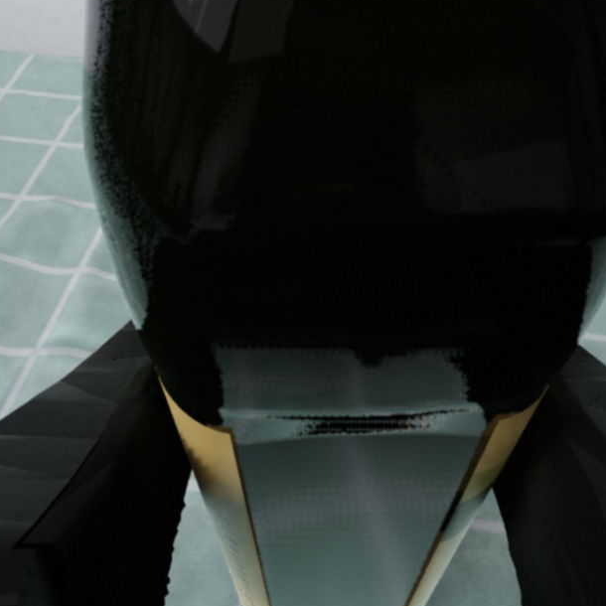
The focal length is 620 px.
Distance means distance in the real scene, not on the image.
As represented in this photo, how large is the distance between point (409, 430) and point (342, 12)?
0.152 feet

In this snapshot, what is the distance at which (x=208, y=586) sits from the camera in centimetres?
19.8

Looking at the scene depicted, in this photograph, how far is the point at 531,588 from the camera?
0.293 feet

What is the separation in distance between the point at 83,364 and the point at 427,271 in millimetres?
59

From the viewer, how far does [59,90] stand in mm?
345

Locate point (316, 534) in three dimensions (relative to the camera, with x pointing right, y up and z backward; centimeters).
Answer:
(0.2, -3.3, -9.7)

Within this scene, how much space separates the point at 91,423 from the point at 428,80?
0.056 m

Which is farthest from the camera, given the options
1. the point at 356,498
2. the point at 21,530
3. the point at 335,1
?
the point at 356,498

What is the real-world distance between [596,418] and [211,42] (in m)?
0.062

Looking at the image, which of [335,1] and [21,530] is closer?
[335,1]

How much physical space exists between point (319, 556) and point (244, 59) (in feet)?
0.292

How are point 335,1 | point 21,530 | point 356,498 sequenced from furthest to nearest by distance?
point 356,498 > point 21,530 > point 335,1

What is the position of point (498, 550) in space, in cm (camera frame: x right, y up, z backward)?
(6.0, -7.5, -19.9)

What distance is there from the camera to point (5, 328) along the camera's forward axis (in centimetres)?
25.2

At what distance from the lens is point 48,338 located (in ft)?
0.804

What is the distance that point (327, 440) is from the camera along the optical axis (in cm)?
7.0

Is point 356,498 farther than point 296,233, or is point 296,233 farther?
point 356,498

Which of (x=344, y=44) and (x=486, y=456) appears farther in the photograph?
(x=486, y=456)

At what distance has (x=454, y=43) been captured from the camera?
3.5 centimetres

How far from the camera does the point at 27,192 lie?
298 mm

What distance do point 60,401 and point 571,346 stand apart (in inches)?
2.29

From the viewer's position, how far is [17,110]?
0.334m

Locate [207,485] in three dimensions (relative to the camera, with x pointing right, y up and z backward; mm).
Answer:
(-12, -22, -83)
